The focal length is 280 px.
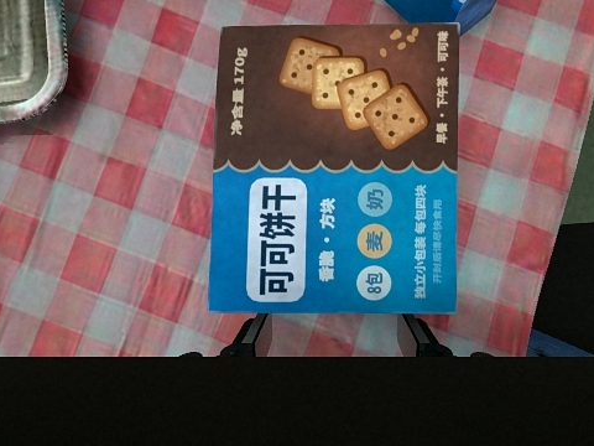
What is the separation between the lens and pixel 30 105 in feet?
0.690

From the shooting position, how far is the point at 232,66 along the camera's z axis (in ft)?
0.523

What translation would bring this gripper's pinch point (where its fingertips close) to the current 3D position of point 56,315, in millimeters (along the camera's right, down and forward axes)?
(-193, 3, 45)

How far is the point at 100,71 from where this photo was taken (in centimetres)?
22.9

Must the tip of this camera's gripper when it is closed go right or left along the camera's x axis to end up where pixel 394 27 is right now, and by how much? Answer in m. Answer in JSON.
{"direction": "right", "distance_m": 0.030}

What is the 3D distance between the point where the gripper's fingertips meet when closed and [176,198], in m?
0.142

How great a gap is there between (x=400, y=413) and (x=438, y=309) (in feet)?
0.485

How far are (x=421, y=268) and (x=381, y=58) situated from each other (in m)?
0.117

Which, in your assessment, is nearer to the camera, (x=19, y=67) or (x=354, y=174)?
(x=354, y=174)

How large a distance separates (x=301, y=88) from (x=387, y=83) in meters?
0.048

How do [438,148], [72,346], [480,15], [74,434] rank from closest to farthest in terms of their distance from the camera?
[74,434], [438,148], [480,15], [72,346]

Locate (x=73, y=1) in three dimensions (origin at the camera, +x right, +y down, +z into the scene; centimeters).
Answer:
(-16.8, -17.0, 23.5)

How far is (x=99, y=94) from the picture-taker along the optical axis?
0.227m

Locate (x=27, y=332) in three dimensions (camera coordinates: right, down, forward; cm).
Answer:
(-18.7, 7.7, 22.1)

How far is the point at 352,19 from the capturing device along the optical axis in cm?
20.7

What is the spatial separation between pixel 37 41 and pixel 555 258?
55.5cm

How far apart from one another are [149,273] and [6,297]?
0.102 meters

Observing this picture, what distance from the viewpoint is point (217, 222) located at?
156mm

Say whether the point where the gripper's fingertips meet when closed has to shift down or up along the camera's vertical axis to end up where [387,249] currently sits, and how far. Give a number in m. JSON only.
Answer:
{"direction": "up", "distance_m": 0.048}

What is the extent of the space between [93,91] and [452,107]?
25.4 cm

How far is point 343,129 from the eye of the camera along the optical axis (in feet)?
0.491

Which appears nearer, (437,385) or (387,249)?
(437,385)

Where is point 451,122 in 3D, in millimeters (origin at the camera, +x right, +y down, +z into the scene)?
(85, -56, 142)

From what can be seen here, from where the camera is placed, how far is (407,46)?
14.6 centimetres

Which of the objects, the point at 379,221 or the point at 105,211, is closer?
the point at 379,221

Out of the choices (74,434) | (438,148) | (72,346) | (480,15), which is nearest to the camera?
(74,434)

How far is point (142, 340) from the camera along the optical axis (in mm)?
210
